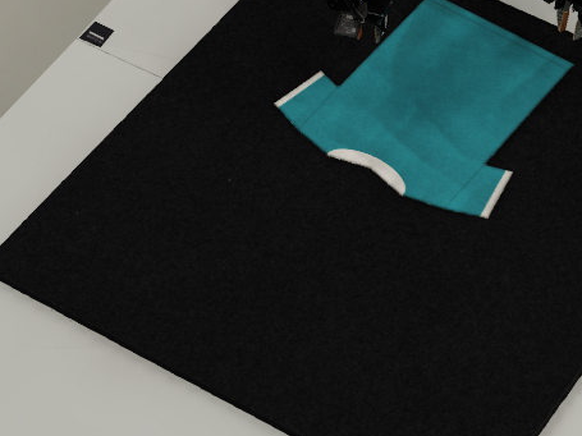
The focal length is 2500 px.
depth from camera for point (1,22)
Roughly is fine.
About 5.7 m
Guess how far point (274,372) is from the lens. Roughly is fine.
About 4.1 m
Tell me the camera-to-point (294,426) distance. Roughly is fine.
About 4.1 m
